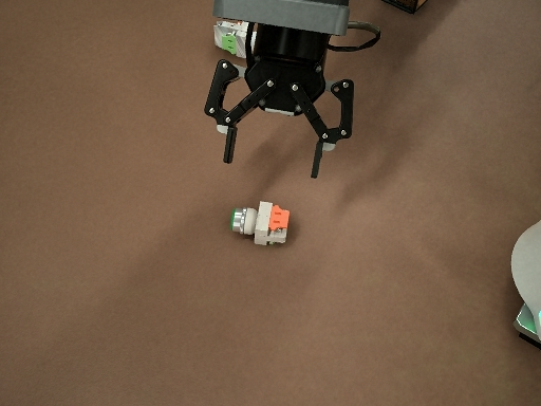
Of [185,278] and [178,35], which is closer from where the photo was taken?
[185,278]

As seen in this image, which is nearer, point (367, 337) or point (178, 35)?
point (367, 337)

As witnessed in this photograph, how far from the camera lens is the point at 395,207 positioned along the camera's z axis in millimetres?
753

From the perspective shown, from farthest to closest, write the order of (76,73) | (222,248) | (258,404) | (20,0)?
(20,0) → (76,73) → (222,248) → (258,404)

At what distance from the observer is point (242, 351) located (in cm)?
64.9

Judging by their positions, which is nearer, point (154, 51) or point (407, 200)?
point (407, 200)

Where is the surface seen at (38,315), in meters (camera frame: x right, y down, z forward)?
(-0.238, 0.116, 0.668)

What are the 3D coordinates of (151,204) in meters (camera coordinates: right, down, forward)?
(-0.137, 0.002, 0.751)

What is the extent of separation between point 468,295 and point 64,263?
43.4 cm

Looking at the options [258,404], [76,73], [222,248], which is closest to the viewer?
[258,404]

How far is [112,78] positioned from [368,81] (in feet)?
1.124

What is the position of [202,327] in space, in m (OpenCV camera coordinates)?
(-0.070, 0.127, 0.663)

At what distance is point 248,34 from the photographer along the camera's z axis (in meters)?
0.627

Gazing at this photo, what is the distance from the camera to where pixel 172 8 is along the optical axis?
37.56 inches

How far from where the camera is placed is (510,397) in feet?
2.054

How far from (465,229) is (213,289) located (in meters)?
0.292

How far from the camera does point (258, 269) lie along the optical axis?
0.703 metres

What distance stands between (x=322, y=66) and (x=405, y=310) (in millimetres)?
266

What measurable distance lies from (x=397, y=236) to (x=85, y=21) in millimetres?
547

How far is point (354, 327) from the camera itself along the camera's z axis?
666mm

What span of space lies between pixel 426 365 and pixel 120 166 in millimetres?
416

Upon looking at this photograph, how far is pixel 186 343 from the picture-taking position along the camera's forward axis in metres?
0.653

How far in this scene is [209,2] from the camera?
96.4cm
